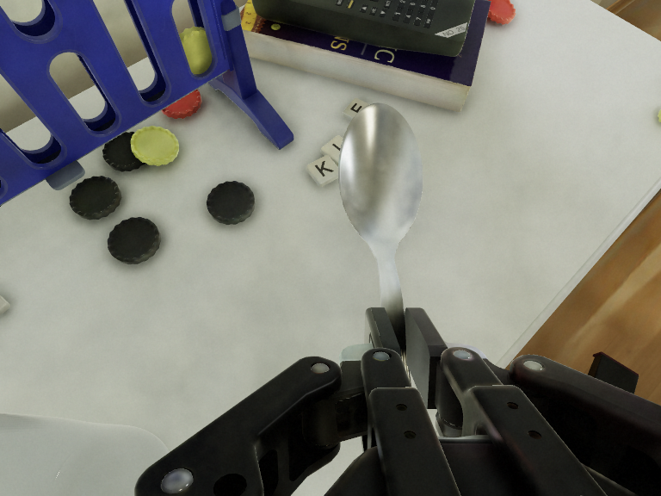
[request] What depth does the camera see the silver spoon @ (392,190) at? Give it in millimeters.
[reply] 202 mm or so.
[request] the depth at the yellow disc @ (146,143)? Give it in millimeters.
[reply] 298 mm, roughly.
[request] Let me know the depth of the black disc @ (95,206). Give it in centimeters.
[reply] I'd say 28.1 cm.
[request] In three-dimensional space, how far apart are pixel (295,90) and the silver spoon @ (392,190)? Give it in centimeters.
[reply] 17.8 cm or so.
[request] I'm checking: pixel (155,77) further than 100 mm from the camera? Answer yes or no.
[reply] Yes
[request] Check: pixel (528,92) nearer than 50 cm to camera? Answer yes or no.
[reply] Yes
